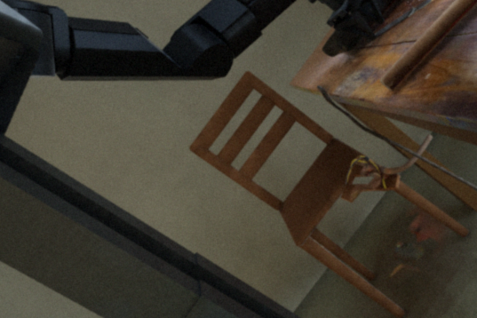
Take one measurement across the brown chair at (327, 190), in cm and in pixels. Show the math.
Actual size ≈ 35.4 cm
Edges: (292, 238), (357, 151)
Apparent size = √((357 - 292)² + (238 - 151)²) = 109 px
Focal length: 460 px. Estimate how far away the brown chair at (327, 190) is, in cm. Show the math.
Depth = focal length × actual size / apparent size = 460 × 35.4 / 109 = 149.4 cm
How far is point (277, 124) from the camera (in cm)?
170.0
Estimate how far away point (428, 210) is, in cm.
152.4
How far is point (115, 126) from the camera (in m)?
1.94
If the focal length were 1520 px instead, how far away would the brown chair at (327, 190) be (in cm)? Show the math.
Depth = focal length × actual size / apparent size = 1520 × 35.4 / 109 = 493.7 cm
